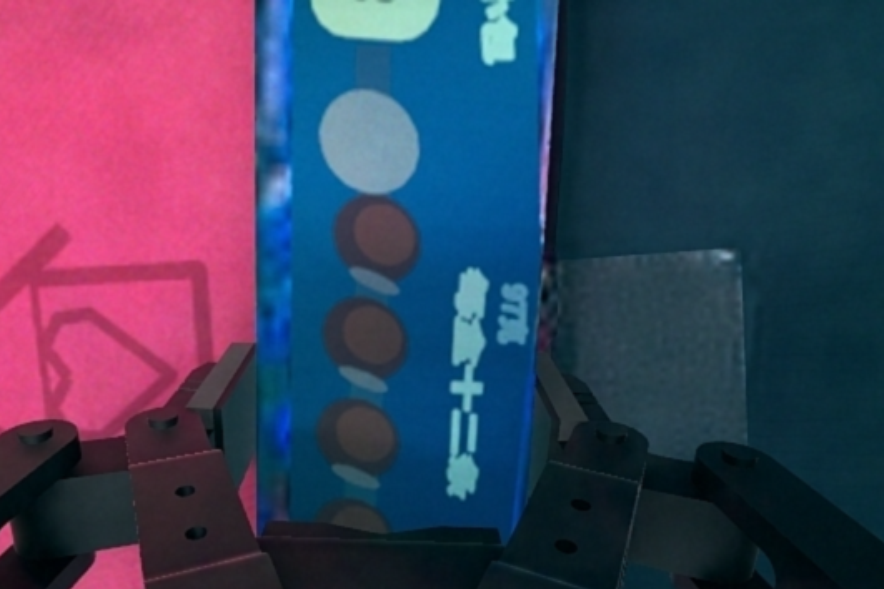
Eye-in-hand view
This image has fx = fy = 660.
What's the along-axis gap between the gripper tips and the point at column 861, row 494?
About 1.3 centimetres, forward only.
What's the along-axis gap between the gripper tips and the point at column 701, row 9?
About 3.3 centimetres, forward only.
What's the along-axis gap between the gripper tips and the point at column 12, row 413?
About 1.1 centimetres, forward only.
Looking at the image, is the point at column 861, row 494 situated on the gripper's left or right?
Right, no doubt.
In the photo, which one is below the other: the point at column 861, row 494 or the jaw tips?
The point at column 861, row 494 appears below the jaw tips in the photo.
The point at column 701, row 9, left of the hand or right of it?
The point at column 701, row 9? right.
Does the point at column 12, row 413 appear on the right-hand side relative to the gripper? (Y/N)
N.
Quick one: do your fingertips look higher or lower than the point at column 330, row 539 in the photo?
The fingertips are higher in the photo.
